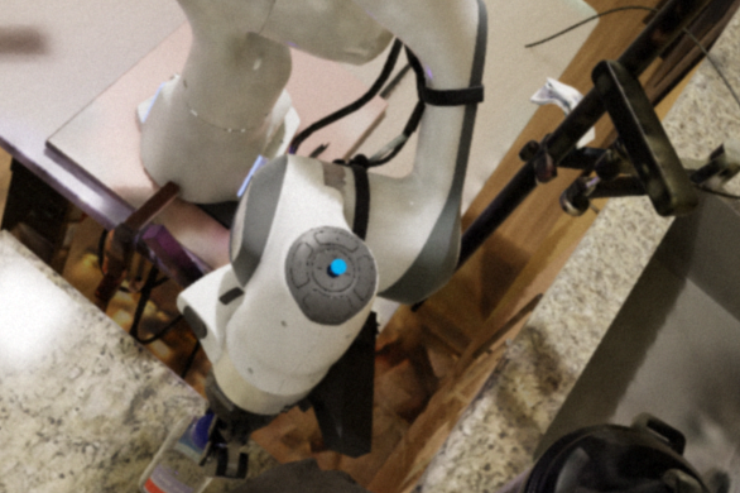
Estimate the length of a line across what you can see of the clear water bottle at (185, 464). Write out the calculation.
Physical size ≈ 5.9 cm
Endpoints: (160, 447), (210, 481)
Apparent size = sqrt((210 - 160)^2 + (481 - 447)^2) = 60 px
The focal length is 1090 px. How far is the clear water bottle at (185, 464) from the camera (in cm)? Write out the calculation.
Distance = focal length * physical size / apparent size = 1090 * 5.9 / 60 = 107.2 cm
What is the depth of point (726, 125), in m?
1.880
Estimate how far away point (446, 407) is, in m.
1.922
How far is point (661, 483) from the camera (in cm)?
113.8
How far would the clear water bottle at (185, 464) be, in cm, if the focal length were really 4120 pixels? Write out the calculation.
Distance = focal length * physical size / apparent size = 4120 * 5.9 / 60 = 405.1 cm
